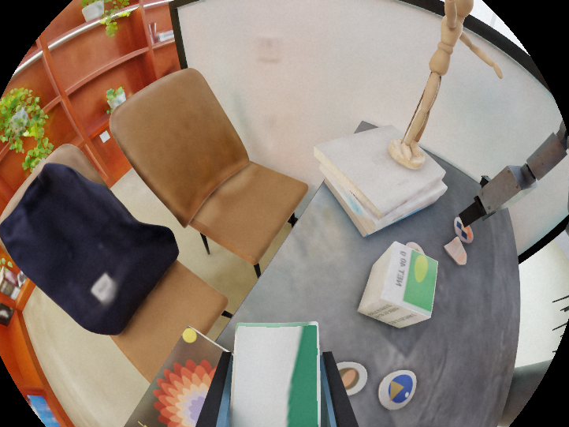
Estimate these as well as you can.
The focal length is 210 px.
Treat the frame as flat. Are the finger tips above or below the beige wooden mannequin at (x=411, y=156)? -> below
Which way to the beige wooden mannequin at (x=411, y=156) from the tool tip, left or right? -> right
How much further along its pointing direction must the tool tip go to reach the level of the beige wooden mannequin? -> approx. 27 cm
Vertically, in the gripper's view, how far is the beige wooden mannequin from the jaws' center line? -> 13 cm up
